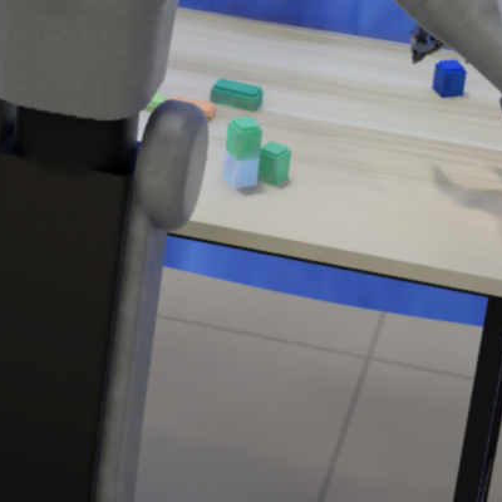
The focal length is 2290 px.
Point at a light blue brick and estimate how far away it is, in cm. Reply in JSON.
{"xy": [232, 172], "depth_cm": 280.3}
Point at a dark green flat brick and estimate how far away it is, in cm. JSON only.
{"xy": [236, 99], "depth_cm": 300.0}
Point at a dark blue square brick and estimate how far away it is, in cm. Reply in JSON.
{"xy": [454, 77], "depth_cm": 307.2}
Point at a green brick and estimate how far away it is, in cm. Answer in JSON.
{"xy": [242, 143], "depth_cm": 277.9}
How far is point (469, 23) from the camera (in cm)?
223.6
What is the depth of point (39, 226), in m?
2.48
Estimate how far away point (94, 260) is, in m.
2.48
